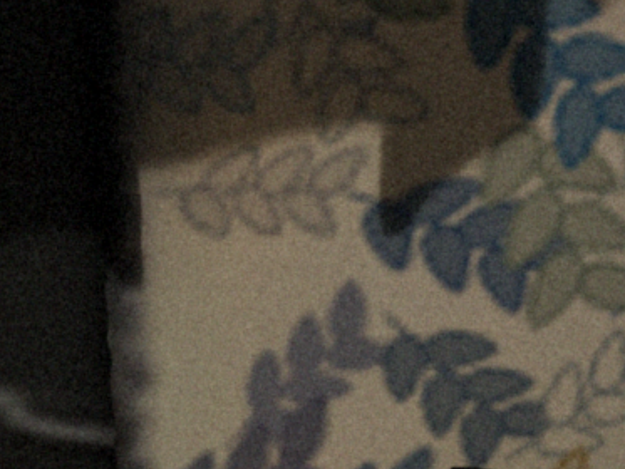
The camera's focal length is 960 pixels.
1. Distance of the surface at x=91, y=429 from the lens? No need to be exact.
Roughly 13cm.
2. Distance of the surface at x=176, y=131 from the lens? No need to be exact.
Roughly 12cm.
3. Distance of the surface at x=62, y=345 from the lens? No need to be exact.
Roughly 13cm.
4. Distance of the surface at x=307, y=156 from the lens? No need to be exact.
Roughly 13cm.
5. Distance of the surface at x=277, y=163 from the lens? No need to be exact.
Roughly 12cm.
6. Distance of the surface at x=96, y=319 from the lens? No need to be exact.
Roughly 13cm.
